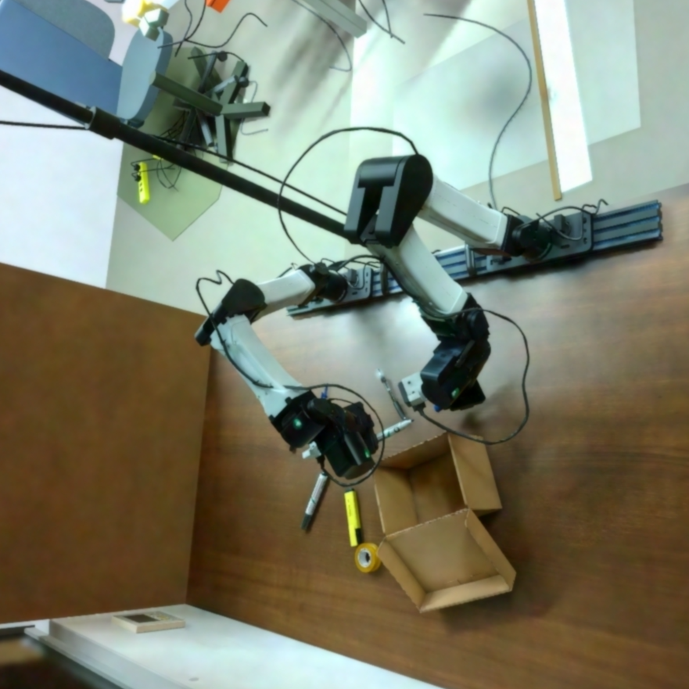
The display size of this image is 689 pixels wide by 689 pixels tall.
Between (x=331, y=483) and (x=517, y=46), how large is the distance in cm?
164.2

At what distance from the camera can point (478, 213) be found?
99.8 centimetres

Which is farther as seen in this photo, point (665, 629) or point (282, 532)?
point (282, 532)

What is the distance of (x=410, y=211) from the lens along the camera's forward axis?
869mm

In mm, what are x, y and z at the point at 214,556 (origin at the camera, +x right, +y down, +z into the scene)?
(-335, 546, 1715)

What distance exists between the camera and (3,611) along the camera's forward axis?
1.446 meters

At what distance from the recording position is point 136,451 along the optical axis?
1.705 m

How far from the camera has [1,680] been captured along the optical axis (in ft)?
3.913

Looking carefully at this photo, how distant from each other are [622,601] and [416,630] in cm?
40.3

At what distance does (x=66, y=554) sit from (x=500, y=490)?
1.031 meters

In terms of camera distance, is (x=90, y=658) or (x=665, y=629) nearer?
(x=665, y=629)

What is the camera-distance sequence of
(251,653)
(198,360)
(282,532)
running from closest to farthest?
(251,653), (282,532), (198,360)

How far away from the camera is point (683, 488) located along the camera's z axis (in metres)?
0.940

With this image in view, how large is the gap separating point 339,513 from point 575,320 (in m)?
0.647

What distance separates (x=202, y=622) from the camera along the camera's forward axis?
156.4 cm

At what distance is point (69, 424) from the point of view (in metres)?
1.586

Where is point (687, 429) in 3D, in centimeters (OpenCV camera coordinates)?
(49.3, 12.2, 95.0)

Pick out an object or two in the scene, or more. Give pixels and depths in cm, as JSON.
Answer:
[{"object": "brown cardboard container", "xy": [418, 533], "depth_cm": 114.7}]
